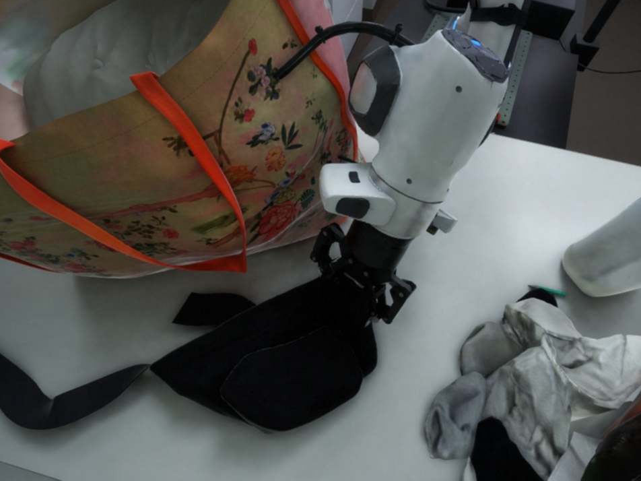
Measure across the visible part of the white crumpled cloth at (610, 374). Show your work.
True size ≈ 8.1 cm
Opposite edges: (610, 410), (612, 336)
Size in the image = √((612 − 610)² + (410 − 336)²) = 74 px
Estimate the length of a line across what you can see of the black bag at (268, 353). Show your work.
True size ≈ 17.2 cm
Opposite edges: (247, 310), (304, 424)
Size in the image = √((304 − 247)² + (424 − 310)²) = 127 px
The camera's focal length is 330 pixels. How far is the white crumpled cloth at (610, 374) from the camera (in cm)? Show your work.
Distance from the camera = focal length × true size ÷ size in the image = 330 × 8.1 ÷ 74 = 36.1 cm
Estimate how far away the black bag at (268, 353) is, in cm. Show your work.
Distance from the camera = focal length × true size ÷ size in the image = 330 × 17.2 ÷ 127 = 44.7 cm
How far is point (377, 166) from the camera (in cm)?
31.9
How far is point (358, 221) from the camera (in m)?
0.36
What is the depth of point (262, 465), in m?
0.41
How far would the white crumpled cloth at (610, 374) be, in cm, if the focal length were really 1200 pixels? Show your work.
Distance from the camera = focal length × true size ÷ size in the image = 1200 × 8.1 ÷ 74 = 131.4 cm
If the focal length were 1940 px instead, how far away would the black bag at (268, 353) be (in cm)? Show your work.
Distance from the camera = focal length × true size ÷ size in the image = 1940 × 17.2 ÷ 127 = 262.7 cm
